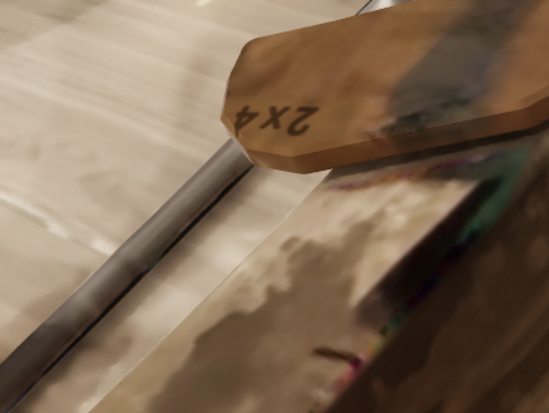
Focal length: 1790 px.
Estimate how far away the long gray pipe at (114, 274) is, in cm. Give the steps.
True size ≈ 2.2 cm
Edge pixels: (102, 262), (131, 291)
Size in the image = √((131 − 102)² + (291 − 262)²) = 41 px
Distance = focal length × true size ÷ size in the image = 1790 × 2.2 ÷ 41 = 96.0 cm
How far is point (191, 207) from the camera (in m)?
1.01
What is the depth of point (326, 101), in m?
0.73
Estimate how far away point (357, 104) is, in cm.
71.8
